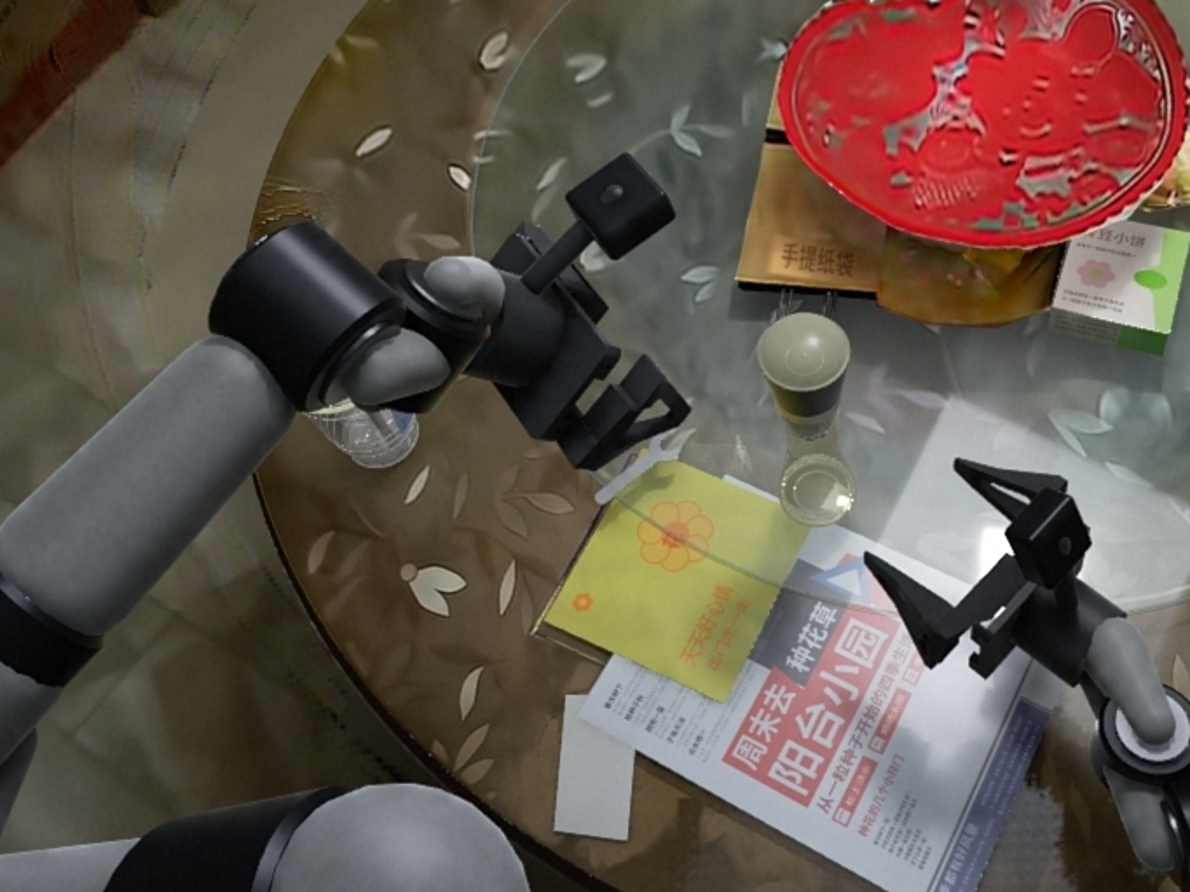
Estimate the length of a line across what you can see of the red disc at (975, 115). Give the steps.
Physical size ≈ 30.6 cm
Endpoints: (804, 159), (1186, 63)
Size in pixels = sqrt((1186 - 804)^2 + (159 - 63)^2) = 394 px
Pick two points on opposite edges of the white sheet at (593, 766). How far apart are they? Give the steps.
Physical size ≈ 5.1 cm
Endpoints: (560, 763), (633, 770)
Size in pixels = sqrt((633 - 560)^2 + (770 - 763)^2) = 73 px
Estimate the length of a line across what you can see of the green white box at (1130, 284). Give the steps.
Physical size ≈ 8.6 cm
Endpoints: (1063, 269), (1177, 295)
Size in pixels = sqrt((1177 - 1063)^2 + (295 - 269)^2) = 117 px
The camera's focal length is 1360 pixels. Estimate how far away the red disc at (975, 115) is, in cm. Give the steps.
Depth = focal length * physical size / size in pixels = 1360 * 30.6 / 394 = 105.6 cm
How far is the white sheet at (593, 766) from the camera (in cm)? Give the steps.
Depth = focal length * physical size / size in pixels = 1360 * 5.1 / 73 = 95.0 cm
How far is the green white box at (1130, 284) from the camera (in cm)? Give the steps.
Depth = focal length * physical size / size in pixels = 1360 * 8.6 / 117 = 100.0 cm
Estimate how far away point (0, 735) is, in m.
0.522
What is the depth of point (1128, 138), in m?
1.037
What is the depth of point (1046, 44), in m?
1.112
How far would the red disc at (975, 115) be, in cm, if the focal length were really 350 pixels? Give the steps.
Depth = focal length * physical size / size in pixels = 350 * 30.6 / 394 = 27.2 cm
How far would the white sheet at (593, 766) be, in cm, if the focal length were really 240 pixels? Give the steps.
Depth = focal length * physical size / size in pixels = 240 * 5.1 / 73 = 16.8 cm
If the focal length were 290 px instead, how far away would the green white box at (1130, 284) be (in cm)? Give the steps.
Depth = focal length * physical size / size in pixels = 290 * 8.6 / 117 = 21.3 cm
